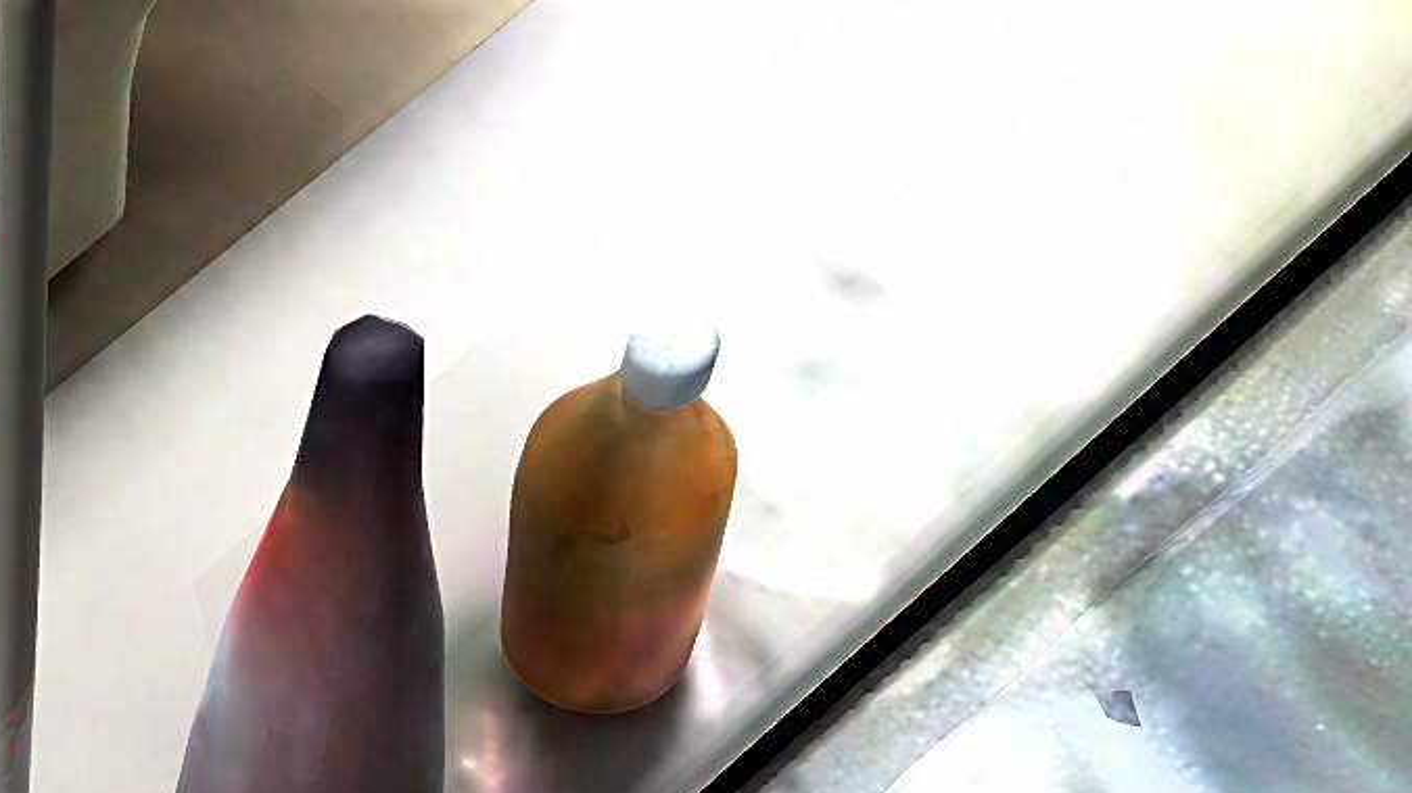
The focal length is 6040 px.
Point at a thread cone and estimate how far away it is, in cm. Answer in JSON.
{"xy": [324, 593], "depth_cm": 197.0}
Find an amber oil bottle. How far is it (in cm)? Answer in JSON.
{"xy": [667, 491], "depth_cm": 205.5}
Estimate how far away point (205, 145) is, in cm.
229.1
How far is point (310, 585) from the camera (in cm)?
196.9
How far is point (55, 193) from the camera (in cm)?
219.0
